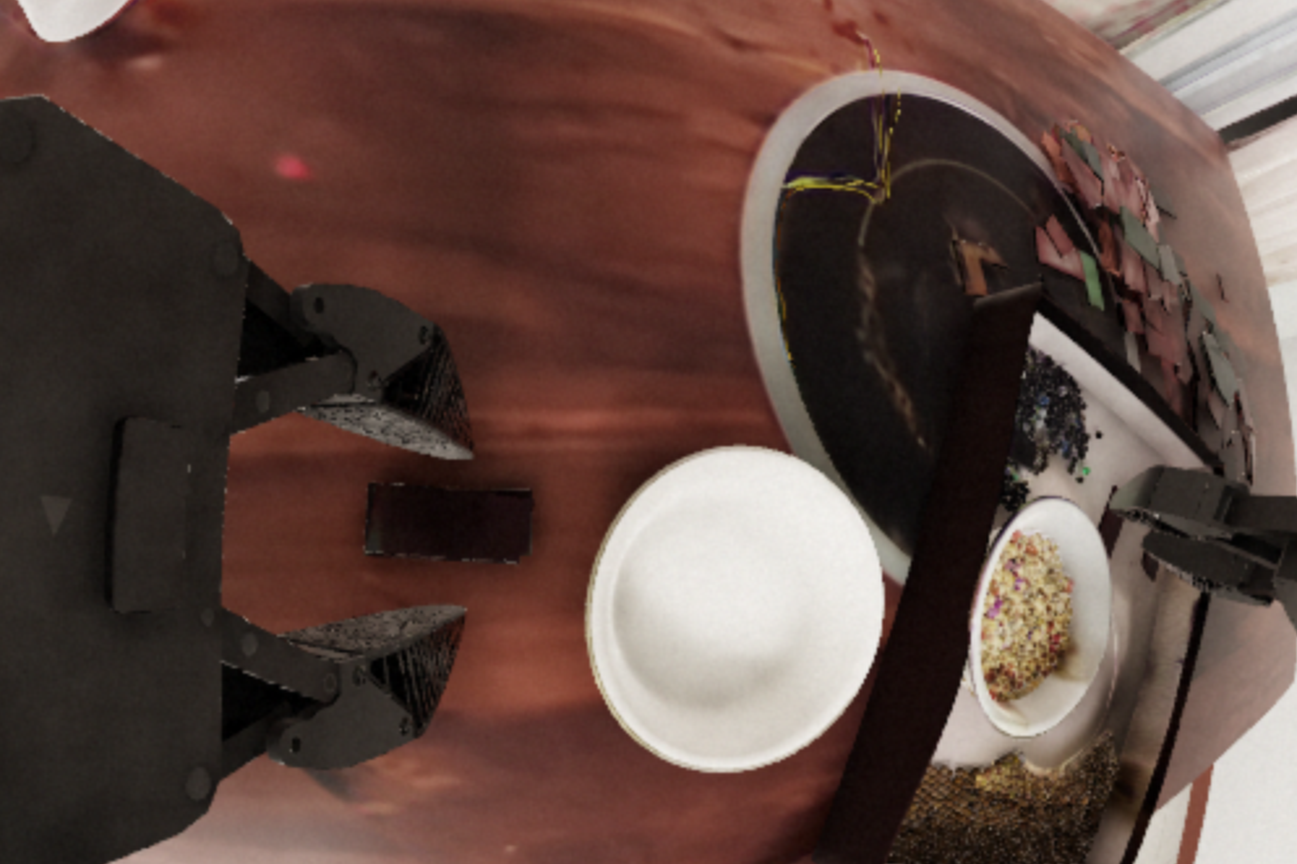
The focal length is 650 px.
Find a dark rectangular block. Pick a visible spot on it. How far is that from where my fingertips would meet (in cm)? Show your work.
Where the fingertips would meet: pixel (458, 532), depth ≈ 19.6 cm
Dark rectangular block: pixel (411, 531), depth ≈ 20.3 cm
Forward = object depth - fingertip depth = 20.3 - 19.6 = 0.7 cm
Right of the fingertips ≈ -2.0 cm
Down from the fingertips ≈ 0.1 cm
Distance = √(forward² + right² + down²) = √(0.7² + (-2.0)² + 0.1²) = 2.1 cm
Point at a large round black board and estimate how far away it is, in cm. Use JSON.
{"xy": [862, 319], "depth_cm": 28.8}
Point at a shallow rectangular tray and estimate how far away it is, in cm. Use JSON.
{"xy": [1149, 716], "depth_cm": 32.7}
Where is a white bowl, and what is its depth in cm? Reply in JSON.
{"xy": [1097, 591], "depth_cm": 27.5}
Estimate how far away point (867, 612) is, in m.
0.23
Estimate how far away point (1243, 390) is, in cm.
44.1
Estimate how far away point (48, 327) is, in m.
0.04
